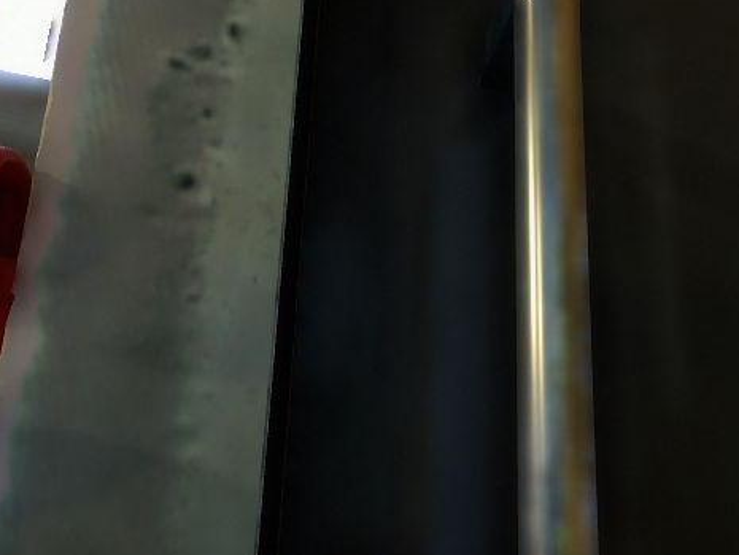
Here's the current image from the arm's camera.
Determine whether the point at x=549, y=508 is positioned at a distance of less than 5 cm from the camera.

no

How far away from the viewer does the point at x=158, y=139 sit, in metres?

It's 0.115 m away.

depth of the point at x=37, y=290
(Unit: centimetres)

Approximately 10.7 cm.

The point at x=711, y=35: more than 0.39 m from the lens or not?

no

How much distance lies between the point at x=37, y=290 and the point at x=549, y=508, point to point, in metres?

I'd say 0.077 m.

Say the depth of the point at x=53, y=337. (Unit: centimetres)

Around 10.5 cm.

